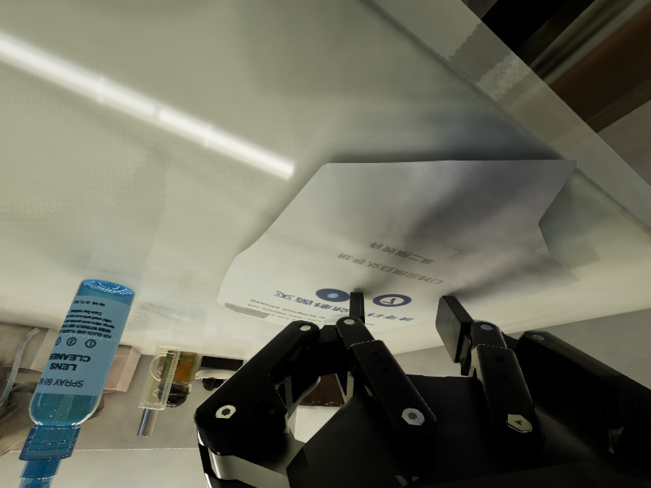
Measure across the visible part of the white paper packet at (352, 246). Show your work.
True size ≈ 12.0 cm
Edge pixels: (245, 249), (545, 243)
Apparent size = √((545 - 245)² + (249 - 243)²) = 300 px
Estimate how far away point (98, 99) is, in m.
0.075
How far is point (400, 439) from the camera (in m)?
0.069
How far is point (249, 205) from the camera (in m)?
0.113
